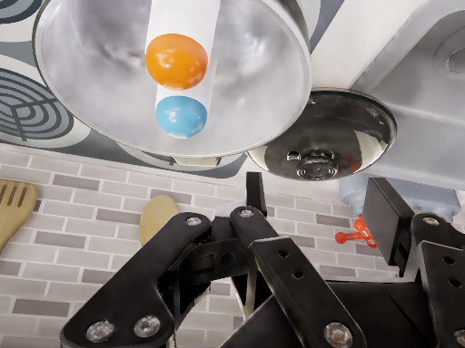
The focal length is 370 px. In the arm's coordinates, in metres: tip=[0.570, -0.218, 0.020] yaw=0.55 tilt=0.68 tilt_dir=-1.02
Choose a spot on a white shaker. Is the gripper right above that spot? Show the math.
White shaker: at (190, 24)
Spot straight below the gripper: (300, 41)
Error right in the image: about -0.058 m
Error up in the image: about 0.044 m
Image right, in the arm's axes = (cos(yaw), sin(yaw)) = (cos(0.55), sin(0.55)) = (0.853, 0.523)
Image up, in the arm's axes = (-sin(yaw), cos(yaw)) = (-0.523, 0.853)
Move = error right * image right + error up * image up = -0.058 * (0.853, 0.523) + 0.044 * (-0.523, 0.853) = (-0.072, 0.007) m
Target = tip + move = (0.570, -0.218) + (-0.072, 0.007) = (0.498, -0.211) m
Distance to move = sqrt((-0.072)^2 + 0.007^2) = 0.072 m
Lined up (within 0.02 m)? 0.072 >= 0.02, so no
